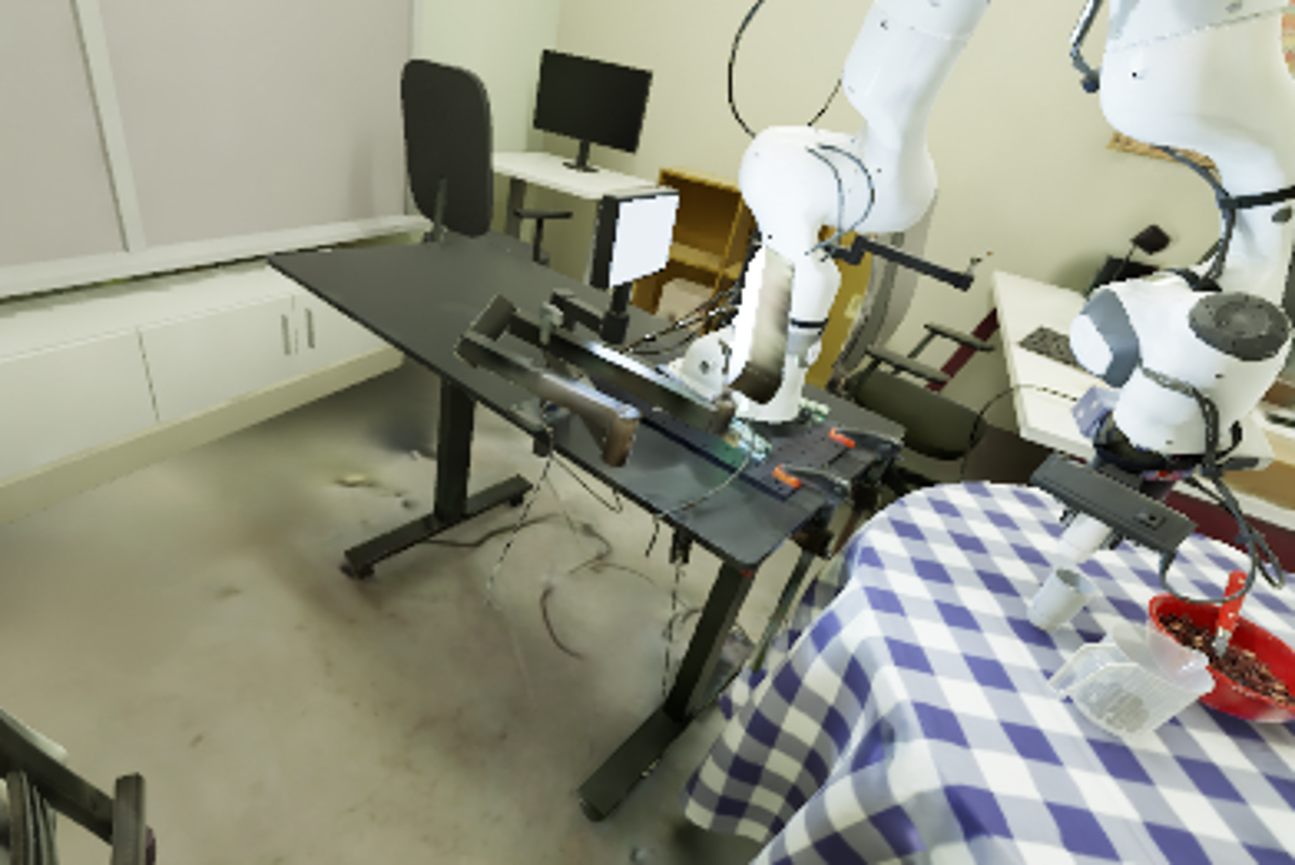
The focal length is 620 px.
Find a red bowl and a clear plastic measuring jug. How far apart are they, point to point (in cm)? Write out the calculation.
Red bowl: pixel (1220, 697), depth ≈ 63.7 cm
Clear plastic measuring jug: pixel (1140, 677), depth ≈ 57.2 cm
Offset in the image plane ≈ 14.8 cm
Depth offset = 63.7 − 57.2 = 6.5 cm
Total distance = √(offset in the image plane² + depth offset²) = √(14.8² + 6.5²) = 16.2 cm
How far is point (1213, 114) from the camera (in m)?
0.518
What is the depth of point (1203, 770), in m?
0.593
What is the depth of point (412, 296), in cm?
126.7
